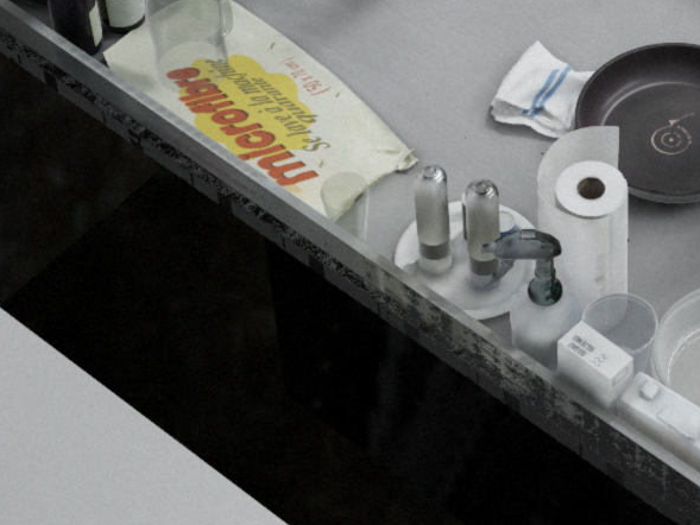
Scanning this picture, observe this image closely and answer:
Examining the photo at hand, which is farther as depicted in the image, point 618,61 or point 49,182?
point 49,182

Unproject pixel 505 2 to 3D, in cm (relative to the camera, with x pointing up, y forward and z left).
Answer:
(42.7, 492.6, -25.6)

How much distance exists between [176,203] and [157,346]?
1.137 ft

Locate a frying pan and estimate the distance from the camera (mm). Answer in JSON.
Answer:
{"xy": [675, 153], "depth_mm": 4704}

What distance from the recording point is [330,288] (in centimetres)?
504.3

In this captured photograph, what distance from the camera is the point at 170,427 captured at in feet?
18.298

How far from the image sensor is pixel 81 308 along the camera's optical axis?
575.9cm

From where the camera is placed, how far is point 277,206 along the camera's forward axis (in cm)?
465.0

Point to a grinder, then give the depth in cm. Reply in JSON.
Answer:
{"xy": [428, 189], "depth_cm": 442.4}

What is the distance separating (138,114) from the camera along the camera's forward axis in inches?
188.88

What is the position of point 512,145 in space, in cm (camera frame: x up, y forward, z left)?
(18.5, 474.0, -25.8)

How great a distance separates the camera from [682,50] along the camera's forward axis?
4.776m

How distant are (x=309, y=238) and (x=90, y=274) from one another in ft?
4.091

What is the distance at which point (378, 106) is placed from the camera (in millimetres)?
4807

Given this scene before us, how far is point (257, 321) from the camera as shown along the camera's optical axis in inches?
224.97

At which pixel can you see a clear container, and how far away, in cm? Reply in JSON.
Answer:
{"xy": [184, 37], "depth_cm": 472.4}

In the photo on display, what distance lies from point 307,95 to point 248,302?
991mm

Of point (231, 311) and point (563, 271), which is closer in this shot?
point (563, 271)

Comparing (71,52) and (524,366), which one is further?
(71,52)

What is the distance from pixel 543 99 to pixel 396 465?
2.839 feet
